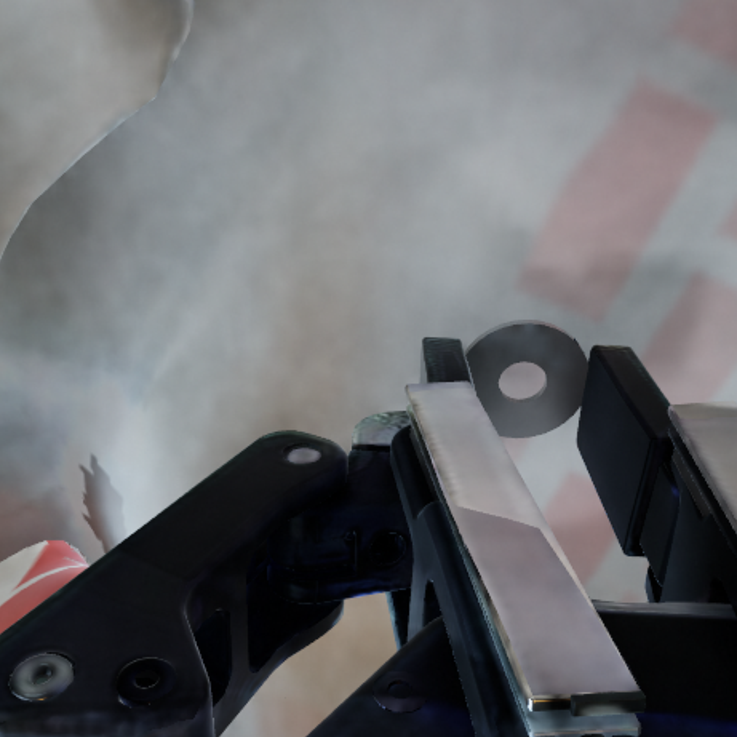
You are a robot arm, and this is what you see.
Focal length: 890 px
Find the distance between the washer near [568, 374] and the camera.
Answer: ~16.8 centimeters.
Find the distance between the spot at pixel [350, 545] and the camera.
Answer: ~12.1 centimeters.
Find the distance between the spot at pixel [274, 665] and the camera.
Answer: ~11.8 centimeters.
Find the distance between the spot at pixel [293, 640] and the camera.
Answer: ~12.0 centimeters.
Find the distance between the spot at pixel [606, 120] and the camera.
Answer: ~17.8 centimeters.
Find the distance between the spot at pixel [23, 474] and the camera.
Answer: ~21.8 centimeters.
